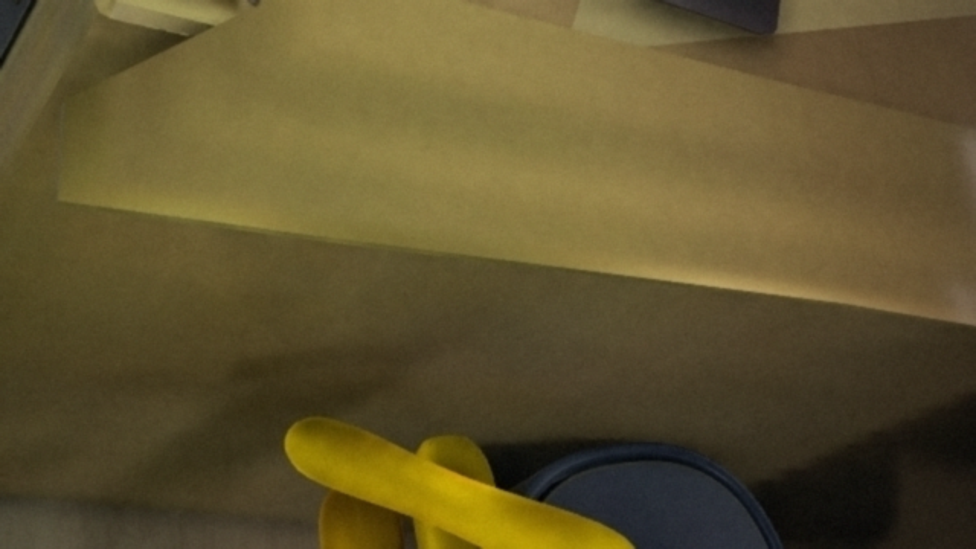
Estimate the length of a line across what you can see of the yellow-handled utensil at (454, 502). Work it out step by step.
True span: about 1.7 cm
Edge pixels: (444, 530), (465, 477)
Apparent span = sqrt((465 - 444)^2 + (530 - 477)^2) = 57 px
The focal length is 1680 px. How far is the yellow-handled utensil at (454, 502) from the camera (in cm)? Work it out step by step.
Depth = focal length * true span / apparent span = 1680 * 1.7 / 57 = 50.1 cm
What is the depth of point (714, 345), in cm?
57.8
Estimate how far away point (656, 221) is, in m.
0.434
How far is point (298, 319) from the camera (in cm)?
53.6
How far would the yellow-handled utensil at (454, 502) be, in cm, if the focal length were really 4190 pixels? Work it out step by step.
Depth = focal length * true span / apparent span = 4190 * 1.7 / 57 = 125.0 cm
